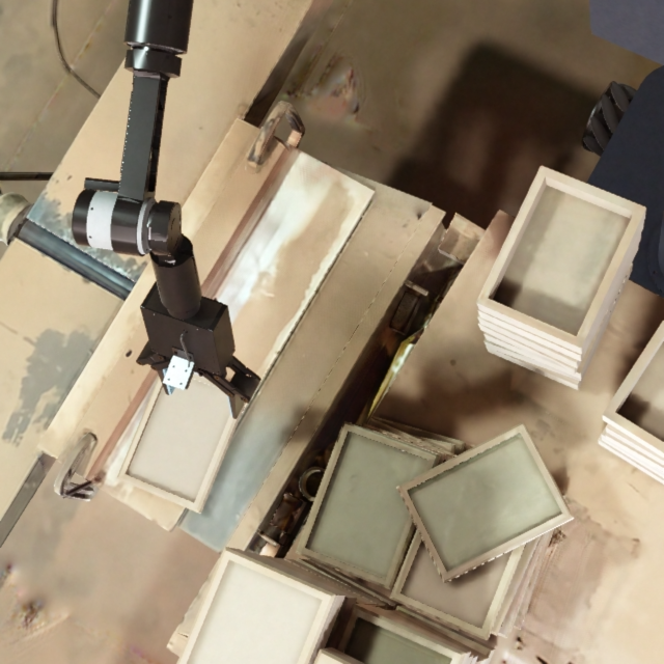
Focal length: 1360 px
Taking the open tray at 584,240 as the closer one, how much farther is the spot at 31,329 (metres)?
0.42 m
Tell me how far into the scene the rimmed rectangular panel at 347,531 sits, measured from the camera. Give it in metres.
1.71 m
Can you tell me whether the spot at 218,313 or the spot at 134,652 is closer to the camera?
the spot at 218,313
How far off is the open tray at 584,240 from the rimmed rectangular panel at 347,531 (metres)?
0.47 m
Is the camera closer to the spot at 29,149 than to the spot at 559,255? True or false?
false
